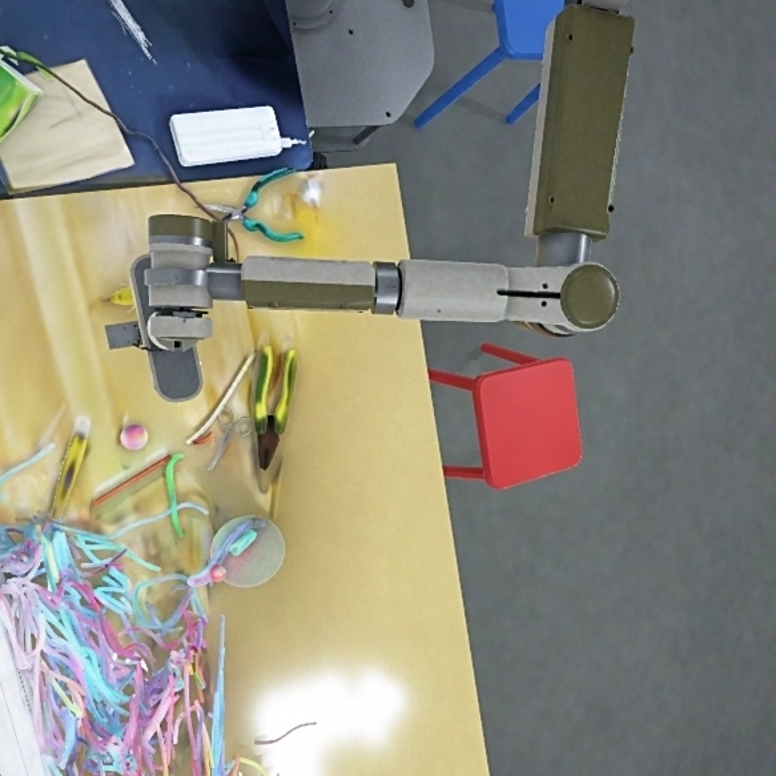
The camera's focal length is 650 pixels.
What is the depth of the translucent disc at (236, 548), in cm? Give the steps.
True size ≈ 9.9 cm
Opposite edges: (236, 518), (236, 585)
Size in pixels = 585 − 518 = 67 px
Distance from the camera = focal length × true size ÷ size in pixels = 650 × 9.9 ÷ 67 = 96.0 cm
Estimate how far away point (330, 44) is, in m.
1.39
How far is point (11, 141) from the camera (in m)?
0.86
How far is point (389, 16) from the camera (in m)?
1.44
